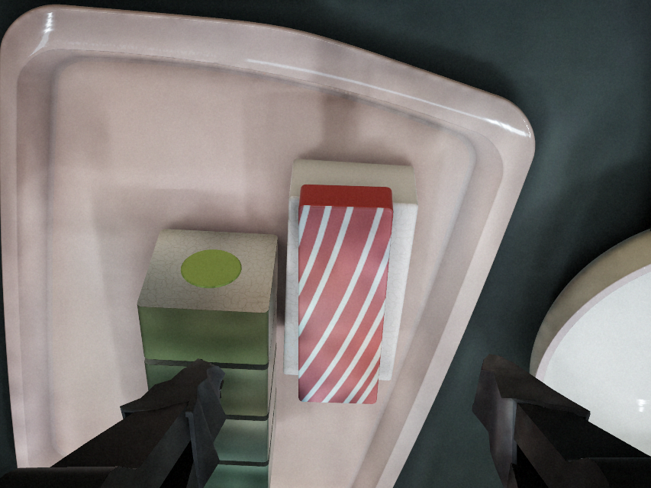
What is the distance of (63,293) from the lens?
0.909 feet

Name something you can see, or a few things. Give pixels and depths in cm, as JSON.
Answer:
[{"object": "green sushi slice", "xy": [230, 296], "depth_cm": 23.4}]

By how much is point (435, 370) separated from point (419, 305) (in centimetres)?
2.5

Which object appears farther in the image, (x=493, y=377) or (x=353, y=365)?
(x=353, y=365)

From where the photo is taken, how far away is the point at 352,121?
0.233 metres

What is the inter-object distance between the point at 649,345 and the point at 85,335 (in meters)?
0.201

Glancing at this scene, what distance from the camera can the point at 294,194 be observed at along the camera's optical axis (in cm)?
22.5

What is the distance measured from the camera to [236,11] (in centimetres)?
21.7

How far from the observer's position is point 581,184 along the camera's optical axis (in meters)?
0.247

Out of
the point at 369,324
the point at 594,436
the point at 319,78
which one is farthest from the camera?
the point at 369,324

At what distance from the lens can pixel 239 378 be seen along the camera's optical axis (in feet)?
0.807

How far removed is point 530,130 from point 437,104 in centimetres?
2.8

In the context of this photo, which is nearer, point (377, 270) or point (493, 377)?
point (493, 377)

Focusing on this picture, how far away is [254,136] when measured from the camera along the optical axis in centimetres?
23.7

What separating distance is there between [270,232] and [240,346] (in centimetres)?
4.1

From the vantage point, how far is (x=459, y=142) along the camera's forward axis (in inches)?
9.30

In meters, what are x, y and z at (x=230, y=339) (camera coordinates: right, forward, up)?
(-0.028, 0.236, -0.028)

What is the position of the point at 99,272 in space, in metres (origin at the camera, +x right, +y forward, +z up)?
(-0.076, 0.271, -0.010)
